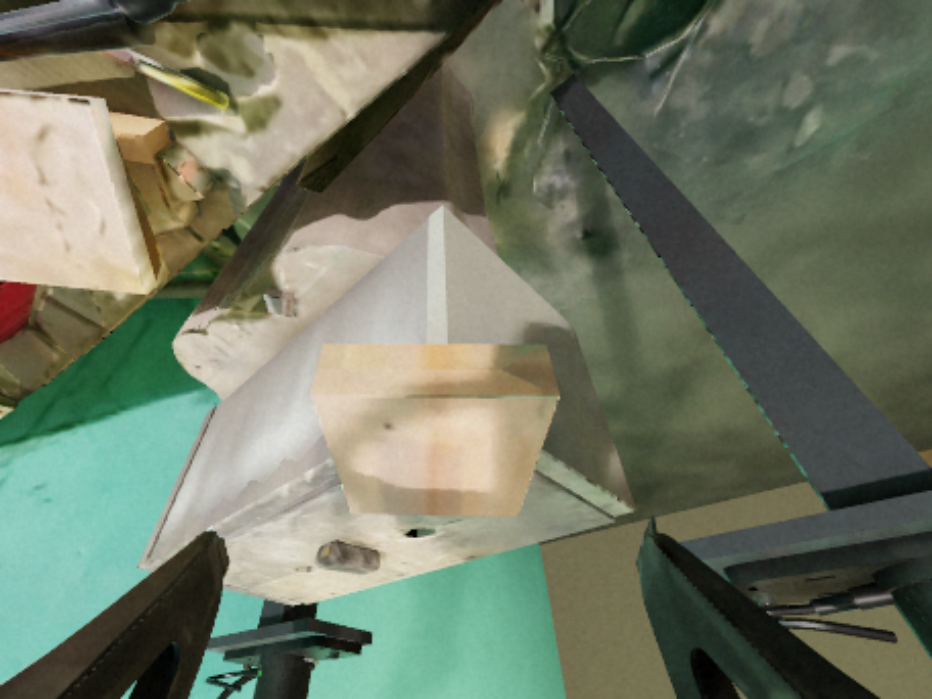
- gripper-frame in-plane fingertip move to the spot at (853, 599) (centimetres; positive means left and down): [-23.9, 15.3]
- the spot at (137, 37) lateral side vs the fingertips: left
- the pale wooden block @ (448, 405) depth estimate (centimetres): 12.4
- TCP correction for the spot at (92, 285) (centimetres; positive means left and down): [15.4, -2.3]
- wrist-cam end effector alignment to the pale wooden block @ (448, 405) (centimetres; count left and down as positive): [-0.5, -1.2]
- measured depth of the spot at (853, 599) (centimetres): 23.5
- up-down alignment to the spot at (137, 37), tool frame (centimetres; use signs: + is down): -11.9
